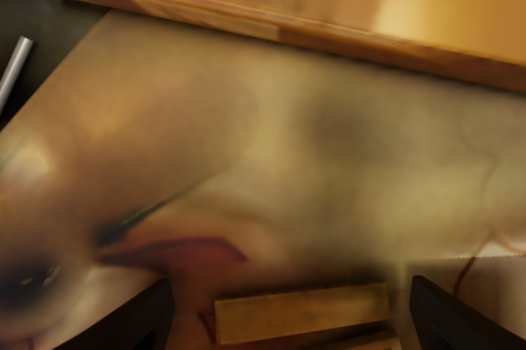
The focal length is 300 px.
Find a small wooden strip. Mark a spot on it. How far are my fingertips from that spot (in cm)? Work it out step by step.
Where the fingertips would meet: pixel (290, 291), depth ≈ 10.3 cm
Small wooden strip: pixel (302, 307), depth ≈ 11.0 cm
Forward = object depth - fingertip depth = 11.0 - 10.3 = 0.7 cm
Right of the fingertips ≈ 0.5 cm
Down from the fingertips ≈ 0.9 cm
Distance = √(forward² + right² + down²) = √(0.7² + 0.5² + 0.9²) = 1.2 cm
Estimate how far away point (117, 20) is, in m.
0.104
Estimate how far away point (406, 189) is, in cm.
10.7
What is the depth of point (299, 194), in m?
0.108
